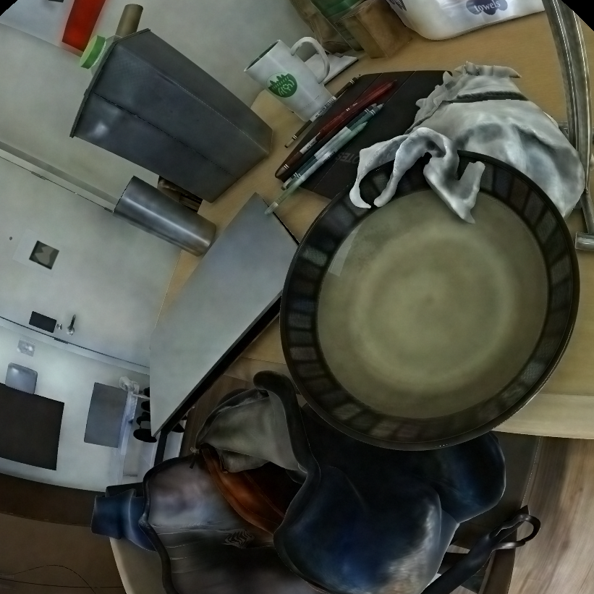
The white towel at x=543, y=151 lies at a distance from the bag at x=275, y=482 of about 0.399 meters.
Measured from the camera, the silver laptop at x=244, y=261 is 0.357 meters away.
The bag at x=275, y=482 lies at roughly 0.283 meters from the camera.
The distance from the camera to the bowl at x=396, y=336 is 0.203 meters.
